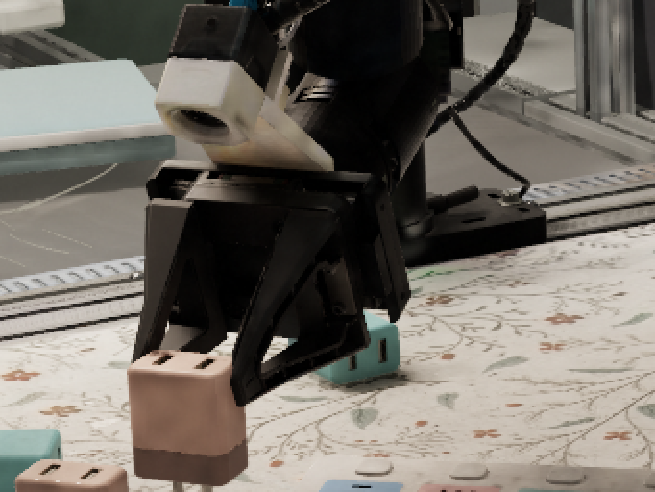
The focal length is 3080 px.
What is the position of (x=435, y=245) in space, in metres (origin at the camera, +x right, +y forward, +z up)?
(0.061, 1.747, 0.001)

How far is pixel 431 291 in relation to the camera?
1690 millimetres

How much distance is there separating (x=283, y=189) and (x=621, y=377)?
1.190 feet

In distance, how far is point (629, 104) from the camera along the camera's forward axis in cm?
207.1

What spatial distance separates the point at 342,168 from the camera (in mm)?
1253

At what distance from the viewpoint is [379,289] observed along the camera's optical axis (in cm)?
123.0

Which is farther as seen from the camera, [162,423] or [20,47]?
[20,47]

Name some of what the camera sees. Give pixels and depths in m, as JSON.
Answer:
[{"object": "pink plug", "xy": [179, 442], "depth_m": 1.180}, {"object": "pale blue case", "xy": [127, 150], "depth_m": 1.993}]

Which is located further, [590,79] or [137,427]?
[590,79]

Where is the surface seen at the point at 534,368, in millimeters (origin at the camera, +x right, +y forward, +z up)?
(105, 1555, -62)

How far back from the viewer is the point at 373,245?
1216mm

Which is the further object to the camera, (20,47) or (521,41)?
(20,47)

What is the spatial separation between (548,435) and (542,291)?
0.231m

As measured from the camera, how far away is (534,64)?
2216 millimetres

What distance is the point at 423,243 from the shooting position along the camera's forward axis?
1743 millimetres

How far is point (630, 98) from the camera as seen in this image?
6.795 ft

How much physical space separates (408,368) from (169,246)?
1.208 feet

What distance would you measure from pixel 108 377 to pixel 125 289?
0.156 meters
